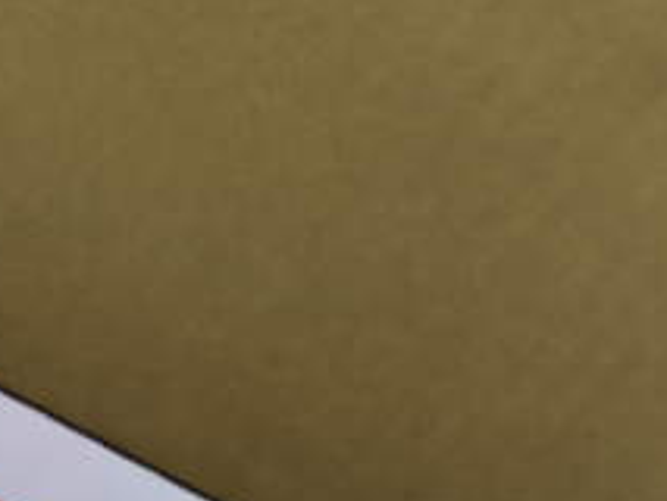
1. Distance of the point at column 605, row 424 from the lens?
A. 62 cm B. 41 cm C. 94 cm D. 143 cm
B.
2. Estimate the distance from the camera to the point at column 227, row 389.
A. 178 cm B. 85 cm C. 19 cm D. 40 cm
D.
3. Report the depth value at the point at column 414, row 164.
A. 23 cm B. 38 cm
B.
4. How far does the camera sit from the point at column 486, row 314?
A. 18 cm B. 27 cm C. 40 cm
C.
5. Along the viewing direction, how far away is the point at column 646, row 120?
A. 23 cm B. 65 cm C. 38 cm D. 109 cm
C.
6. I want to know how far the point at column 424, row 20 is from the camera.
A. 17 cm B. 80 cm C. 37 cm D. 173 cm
C.
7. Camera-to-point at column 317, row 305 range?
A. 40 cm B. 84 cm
A.
